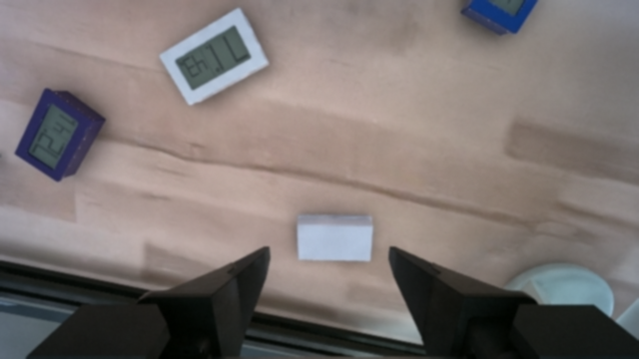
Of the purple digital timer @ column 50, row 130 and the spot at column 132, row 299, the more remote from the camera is the spot at column 132, row 299.
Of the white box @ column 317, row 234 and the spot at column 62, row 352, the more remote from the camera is the white box @ column 317, row 234.
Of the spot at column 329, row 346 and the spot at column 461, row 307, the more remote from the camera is the spot at column 329, row 346.
